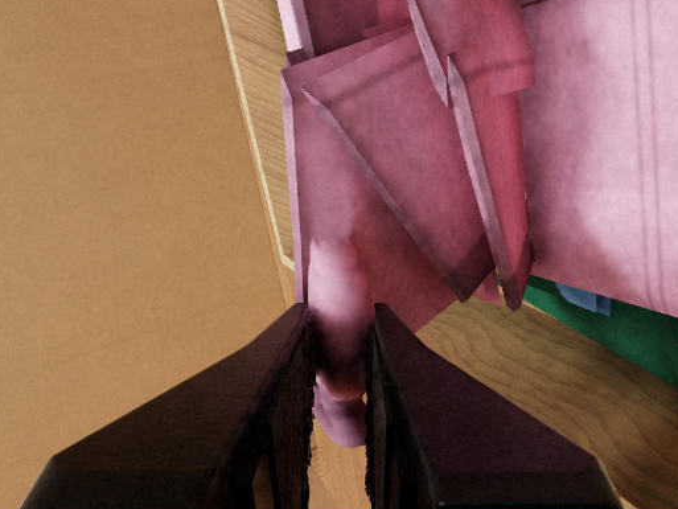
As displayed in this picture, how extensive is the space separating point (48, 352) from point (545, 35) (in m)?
0.501

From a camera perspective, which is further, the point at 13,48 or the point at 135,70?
the point at 135,70

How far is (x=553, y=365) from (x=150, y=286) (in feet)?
1.386

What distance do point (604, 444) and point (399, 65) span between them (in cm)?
11.8

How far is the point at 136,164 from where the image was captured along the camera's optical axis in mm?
478

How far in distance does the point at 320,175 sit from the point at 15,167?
408mm

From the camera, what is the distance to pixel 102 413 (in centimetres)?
54.2

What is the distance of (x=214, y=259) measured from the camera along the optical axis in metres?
0.543

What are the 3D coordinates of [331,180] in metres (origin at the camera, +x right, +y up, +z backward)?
(-0.002, 0.017, -0.123)

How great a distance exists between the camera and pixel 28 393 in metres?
0.501

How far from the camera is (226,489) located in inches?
2.41

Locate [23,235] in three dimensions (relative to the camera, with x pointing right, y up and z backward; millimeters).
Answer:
(-264, 16, -455)

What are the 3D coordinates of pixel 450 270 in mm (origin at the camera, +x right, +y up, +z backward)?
(32, -4, -151)

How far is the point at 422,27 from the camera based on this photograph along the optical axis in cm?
11.1

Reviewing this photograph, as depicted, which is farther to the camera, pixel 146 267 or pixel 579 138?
pixel 146 267

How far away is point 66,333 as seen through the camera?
49.9cm

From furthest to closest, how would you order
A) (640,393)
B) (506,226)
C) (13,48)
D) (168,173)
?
(168,173) → (13,48) → (640,393) → (506,226)

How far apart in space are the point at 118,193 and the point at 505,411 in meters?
0.470

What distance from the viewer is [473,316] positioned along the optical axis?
22.4 centimetres

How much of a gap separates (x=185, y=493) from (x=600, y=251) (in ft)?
0.430

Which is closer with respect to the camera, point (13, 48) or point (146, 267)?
point (13, 48)

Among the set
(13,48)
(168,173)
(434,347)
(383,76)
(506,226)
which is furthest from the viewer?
(168,173)

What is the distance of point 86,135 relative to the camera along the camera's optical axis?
17.79 inches
